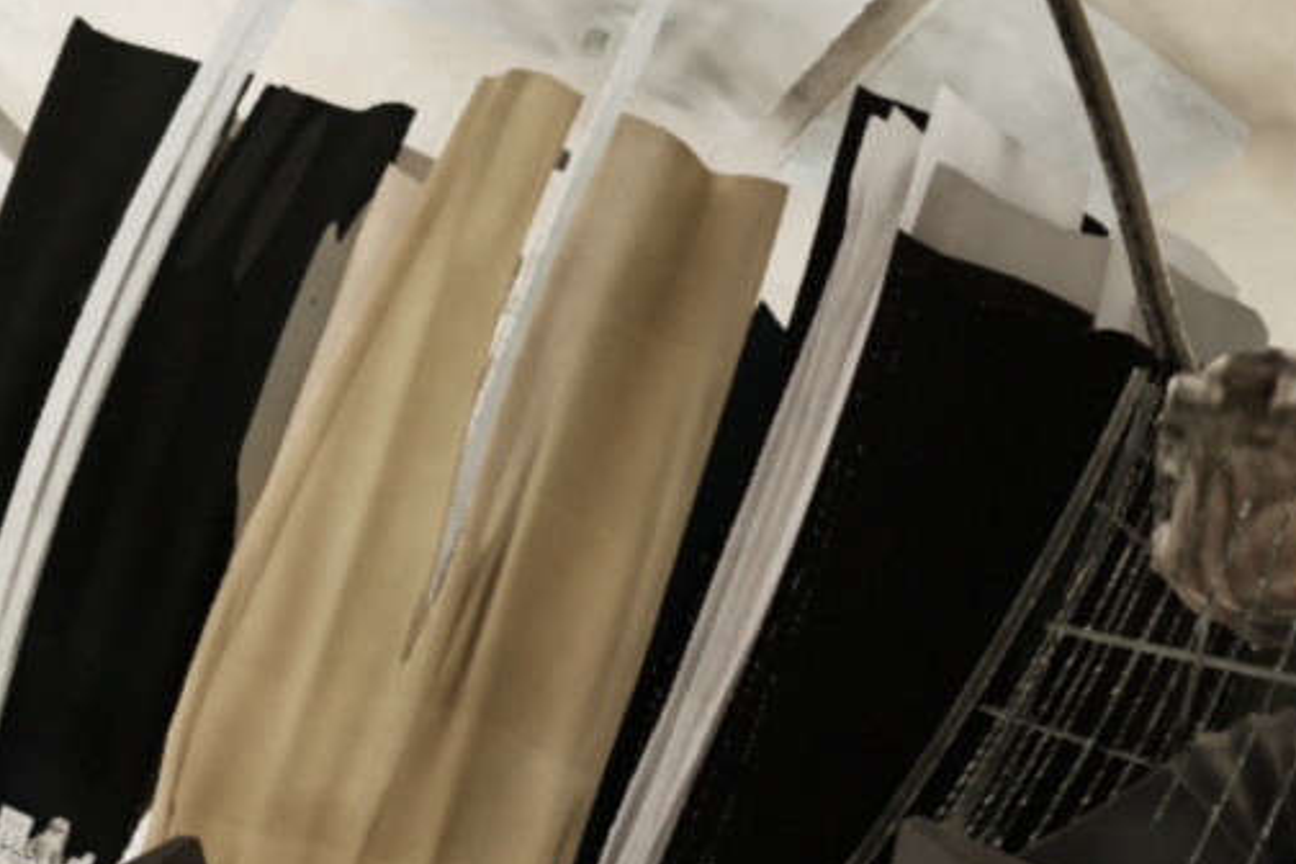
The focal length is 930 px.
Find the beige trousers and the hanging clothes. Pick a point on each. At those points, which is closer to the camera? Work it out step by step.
Beige trousers: at (307, 790), depth ≈ 72.8 cm
Hanging clothes: at (122, 582), depth ≈ 90.1 cm
Depths: 72.8 < 90.1
Closer to the camera: beige trousers
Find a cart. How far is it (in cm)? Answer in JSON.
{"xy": [1153, 392], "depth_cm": 50.3}
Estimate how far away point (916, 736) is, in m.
0.548
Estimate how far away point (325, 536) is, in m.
0.726
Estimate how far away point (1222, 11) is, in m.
0.626
